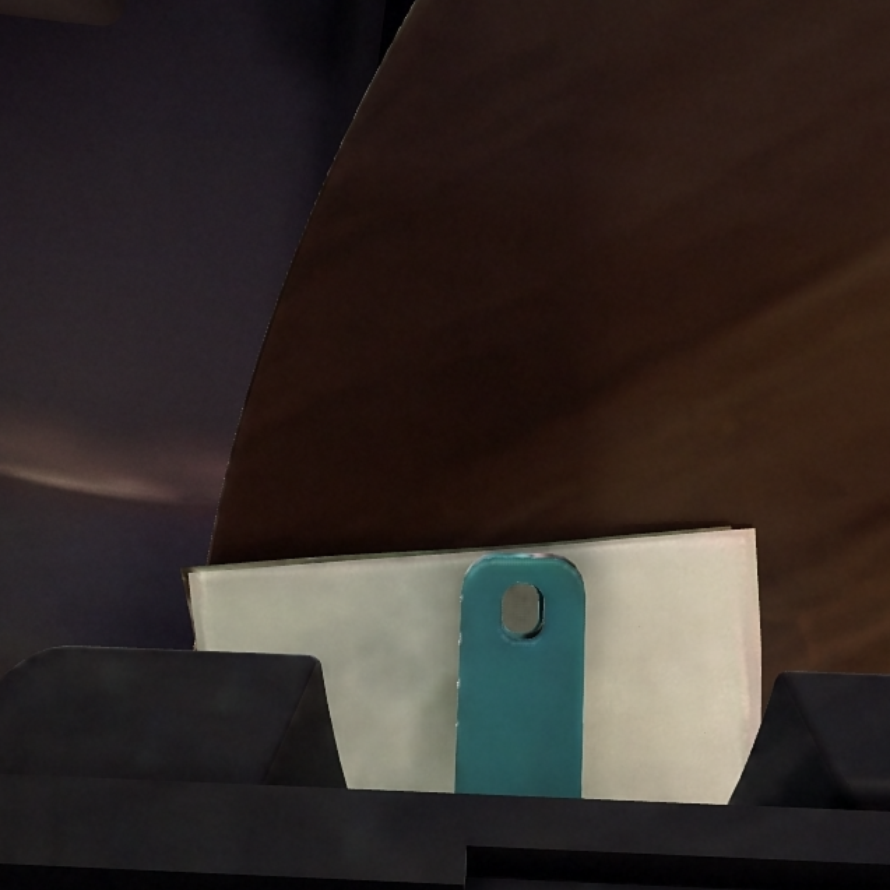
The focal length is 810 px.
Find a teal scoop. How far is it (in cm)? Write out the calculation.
Location: (517, 750)
Endpoints: (458, 673), (583, 676)
Apparent span = √((583 − 458)² + (676 − 673)²) = 125 px
Real span ≈ 2.2 cm
Depth = focal length × real span ÷ apparent span = 810 × 2.2 ÷ 125 = 14.3 cm
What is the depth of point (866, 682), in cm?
5.0
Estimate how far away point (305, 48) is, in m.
0.799
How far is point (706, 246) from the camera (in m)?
0.165
